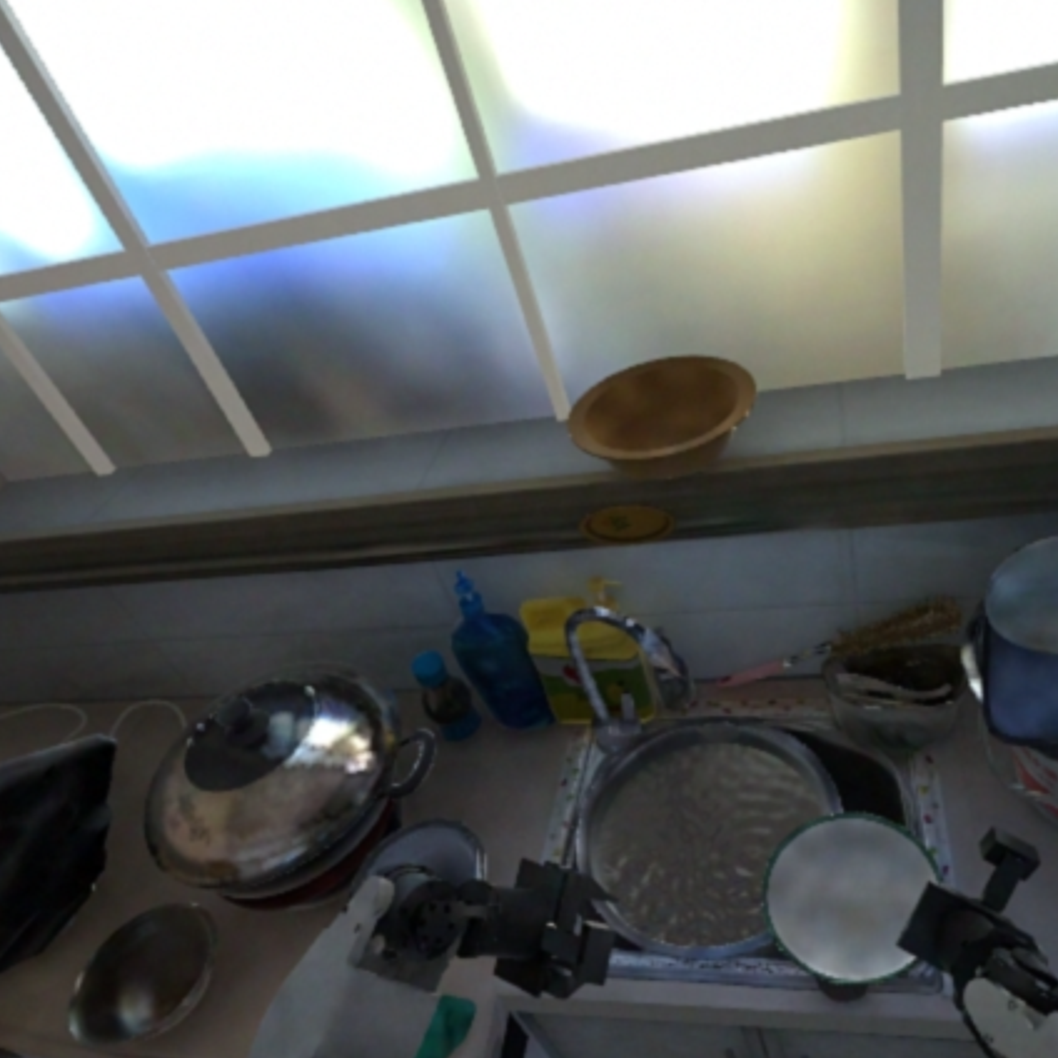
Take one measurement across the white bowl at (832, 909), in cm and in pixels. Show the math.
Actual size: about 18.4 cm
Opposite edges: (824, 980), (871, 814)
Apparent size = sqrt((871 - 824)^2 + (980 - 814)^2) = 173 px
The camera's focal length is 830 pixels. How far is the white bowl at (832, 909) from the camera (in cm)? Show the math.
Depth = focal length * actual size / apparent size = 830 * 18.4 / 173 = 88.3 cm
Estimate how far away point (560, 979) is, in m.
0.736
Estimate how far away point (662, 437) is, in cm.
113.5
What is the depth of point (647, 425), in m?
1.148
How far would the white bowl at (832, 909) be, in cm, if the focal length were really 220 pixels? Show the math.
Depth = focal length * actual size / apparent size = 220 * 18.4 / 173 = 23.4 cm
